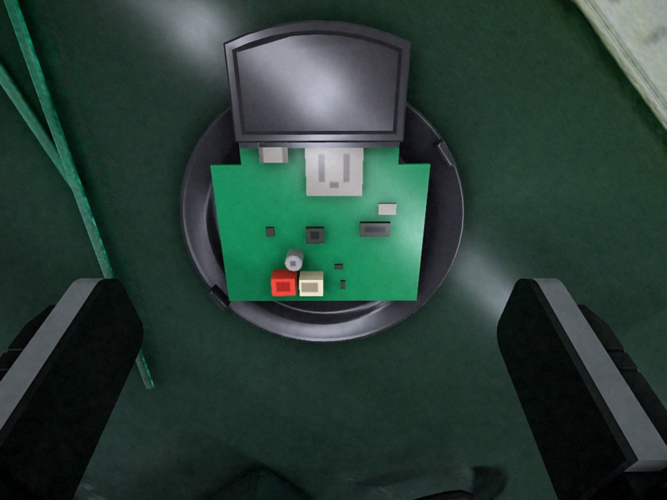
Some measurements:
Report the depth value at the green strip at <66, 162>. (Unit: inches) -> 4.5 in.
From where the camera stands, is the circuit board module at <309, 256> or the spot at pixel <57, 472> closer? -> The spot at pixel <57, 472>.
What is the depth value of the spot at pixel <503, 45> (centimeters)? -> 10.5 cm.
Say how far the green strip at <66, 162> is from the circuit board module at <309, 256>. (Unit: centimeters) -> 7.8 cm.
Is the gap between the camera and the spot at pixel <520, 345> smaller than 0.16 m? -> Yes.
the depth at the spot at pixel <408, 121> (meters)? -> 0.107 m.
